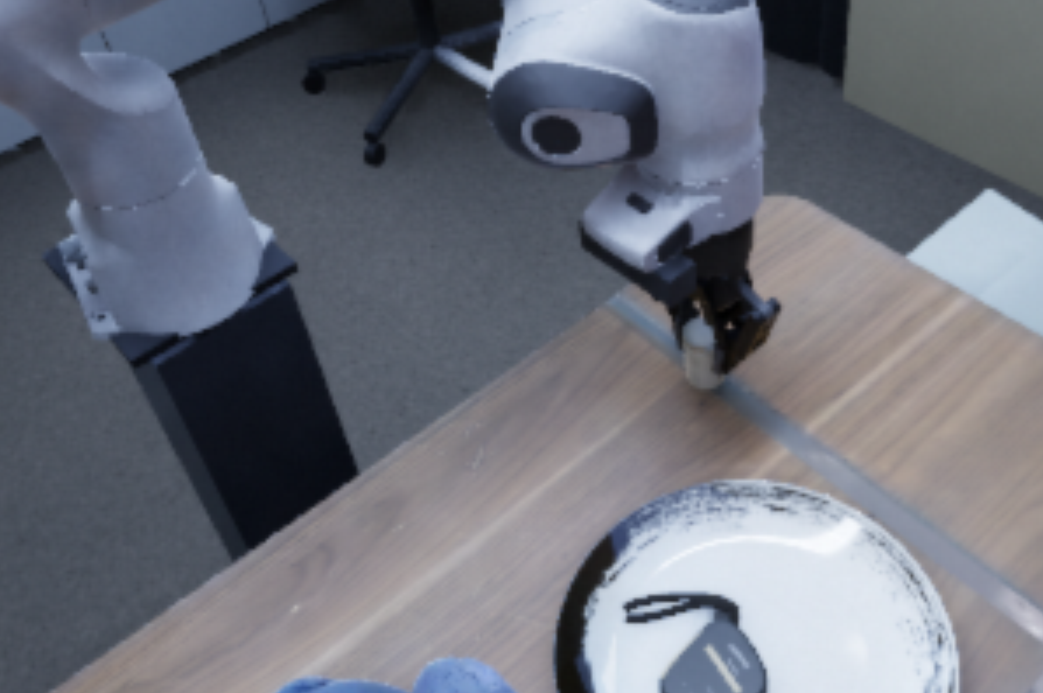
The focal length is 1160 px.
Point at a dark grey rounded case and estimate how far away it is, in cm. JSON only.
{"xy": [736, 684], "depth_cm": 72.7}
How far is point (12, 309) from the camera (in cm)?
239.6
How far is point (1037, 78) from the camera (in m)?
2.224
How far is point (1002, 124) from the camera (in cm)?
234.5
